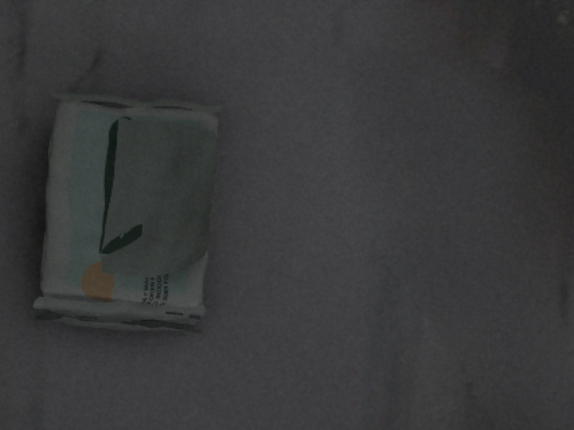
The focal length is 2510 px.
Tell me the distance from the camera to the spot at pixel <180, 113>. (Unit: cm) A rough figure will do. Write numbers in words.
One hundred thirty-one centimetres

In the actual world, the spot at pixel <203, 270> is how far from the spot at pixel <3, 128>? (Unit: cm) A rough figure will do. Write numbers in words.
Fifteen centimetres

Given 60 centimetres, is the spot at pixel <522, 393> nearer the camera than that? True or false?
False

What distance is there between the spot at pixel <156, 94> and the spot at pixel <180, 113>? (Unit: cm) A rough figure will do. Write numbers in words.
Five centimetres

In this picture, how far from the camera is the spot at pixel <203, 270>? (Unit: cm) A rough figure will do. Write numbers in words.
One hundred twenty-nine centimetres

